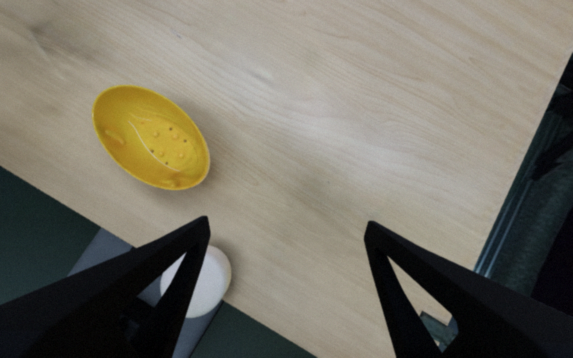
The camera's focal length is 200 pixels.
the yellow soap dish grasp width: 78 mm
